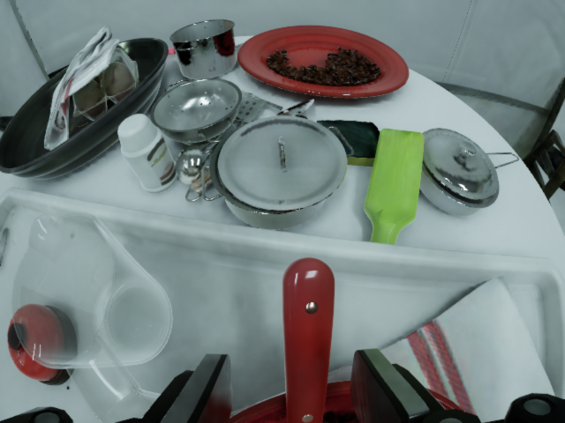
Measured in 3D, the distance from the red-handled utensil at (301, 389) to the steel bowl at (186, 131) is 0.212 metres.
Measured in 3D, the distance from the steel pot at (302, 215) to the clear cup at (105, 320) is 0.146 metres.
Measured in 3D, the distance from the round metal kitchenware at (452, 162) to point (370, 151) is 0.081 metres.
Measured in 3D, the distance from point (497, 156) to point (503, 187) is 0.056 metres.
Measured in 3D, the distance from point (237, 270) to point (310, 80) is 0.242 metres.
